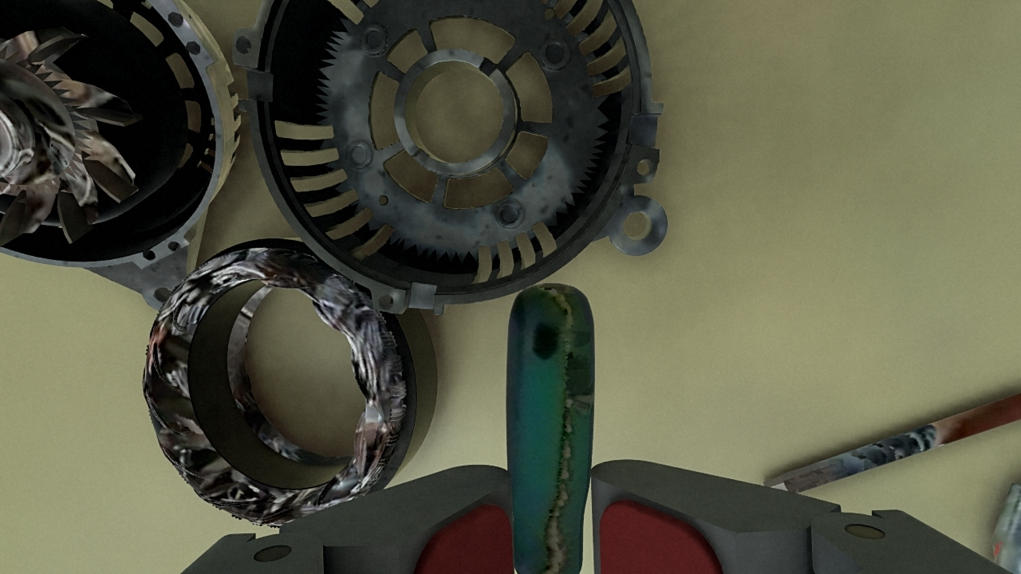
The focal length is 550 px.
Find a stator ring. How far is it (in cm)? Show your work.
Pixel: (189, 426)
Opposite edges: (157, 313), (408, 463)
Apparent span = sqrt((408 - 157)^2 + (463 - 313)^2) = 292 px
Actual span: about 12.3 cm
Distance = focal length * actual span / apparent span = 550 * 12.3 / 292 = 23.2 cm
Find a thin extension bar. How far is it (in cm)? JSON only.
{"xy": [853, 458], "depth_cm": 22.4}
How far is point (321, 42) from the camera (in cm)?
21.9
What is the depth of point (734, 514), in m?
0.105
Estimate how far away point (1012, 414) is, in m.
0.208
